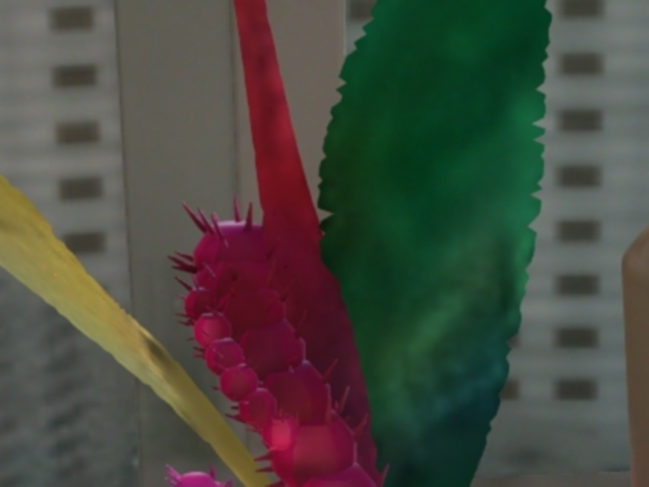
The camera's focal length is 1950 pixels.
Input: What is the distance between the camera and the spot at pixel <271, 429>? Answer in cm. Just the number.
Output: 36.0
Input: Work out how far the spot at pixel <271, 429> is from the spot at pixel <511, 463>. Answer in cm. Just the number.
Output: 26.2
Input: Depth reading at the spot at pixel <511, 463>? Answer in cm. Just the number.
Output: 61.0
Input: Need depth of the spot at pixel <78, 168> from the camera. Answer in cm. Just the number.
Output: 58.0
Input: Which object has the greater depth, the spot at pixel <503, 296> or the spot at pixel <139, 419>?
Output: spot at pixel <139, 419>
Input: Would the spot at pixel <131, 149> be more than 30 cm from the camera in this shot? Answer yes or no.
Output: Yes.
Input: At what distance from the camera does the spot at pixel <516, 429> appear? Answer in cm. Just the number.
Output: 60.7
